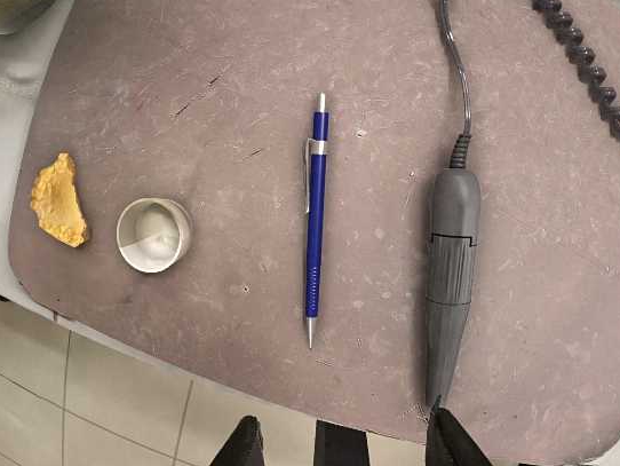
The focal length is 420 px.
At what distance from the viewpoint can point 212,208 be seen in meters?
0.26

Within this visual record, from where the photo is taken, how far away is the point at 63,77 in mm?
258

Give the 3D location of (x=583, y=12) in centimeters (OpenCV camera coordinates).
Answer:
(19.4, -16.4, 23.0)

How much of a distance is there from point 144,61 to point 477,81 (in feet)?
0.72

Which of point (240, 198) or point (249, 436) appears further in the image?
point (240, 198)

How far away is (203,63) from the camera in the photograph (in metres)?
0.25

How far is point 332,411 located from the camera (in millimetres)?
274

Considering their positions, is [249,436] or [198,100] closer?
[249,436]

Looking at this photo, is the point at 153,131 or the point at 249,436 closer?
the point at 249,436

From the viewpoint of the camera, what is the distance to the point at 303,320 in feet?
0.88

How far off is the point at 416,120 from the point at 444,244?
0.08m

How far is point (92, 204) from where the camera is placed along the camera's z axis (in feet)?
0.88

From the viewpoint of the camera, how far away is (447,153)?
0.25 m

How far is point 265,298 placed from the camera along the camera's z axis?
0.27 meters

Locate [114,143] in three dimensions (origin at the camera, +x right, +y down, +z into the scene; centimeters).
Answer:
(-13.3, -6.1, 26.1)

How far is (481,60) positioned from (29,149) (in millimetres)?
326

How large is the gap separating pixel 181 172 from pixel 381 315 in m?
0.16
